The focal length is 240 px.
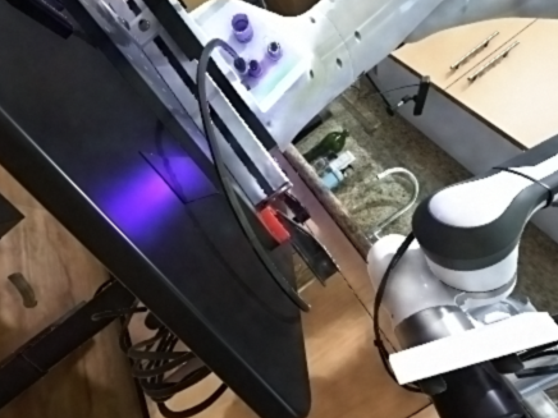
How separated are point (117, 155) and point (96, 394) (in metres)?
0.889

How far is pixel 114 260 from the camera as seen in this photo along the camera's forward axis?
94 millimetres

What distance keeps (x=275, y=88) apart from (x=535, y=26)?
1.206 m

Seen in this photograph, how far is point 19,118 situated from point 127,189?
0.040 metres

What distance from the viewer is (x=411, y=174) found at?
993 millimetres

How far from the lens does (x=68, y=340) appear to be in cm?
39.0

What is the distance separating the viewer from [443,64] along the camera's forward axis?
35.67 inches

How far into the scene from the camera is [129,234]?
96mm

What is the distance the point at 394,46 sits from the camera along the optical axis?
0.319 m

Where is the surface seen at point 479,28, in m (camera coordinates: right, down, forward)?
(0.789, -0.710, 0.891)

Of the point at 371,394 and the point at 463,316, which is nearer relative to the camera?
the point at 463,316

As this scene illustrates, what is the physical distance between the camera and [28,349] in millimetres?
394

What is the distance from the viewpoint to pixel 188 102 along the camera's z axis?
263 millimetres

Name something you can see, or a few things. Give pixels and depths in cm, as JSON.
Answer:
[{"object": "cord", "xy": [200, 87], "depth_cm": 15.3}]

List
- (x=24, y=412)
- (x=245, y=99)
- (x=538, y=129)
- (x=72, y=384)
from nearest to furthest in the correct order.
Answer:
(x=245, y=99) → (x=24, y=412) → (x=72, y=384) → (x=538, y=129)

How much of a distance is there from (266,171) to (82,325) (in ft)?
1.263

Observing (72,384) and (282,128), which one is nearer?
(282,128)

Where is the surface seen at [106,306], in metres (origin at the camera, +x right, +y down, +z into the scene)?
(-0.257, 0.145, 0.377)
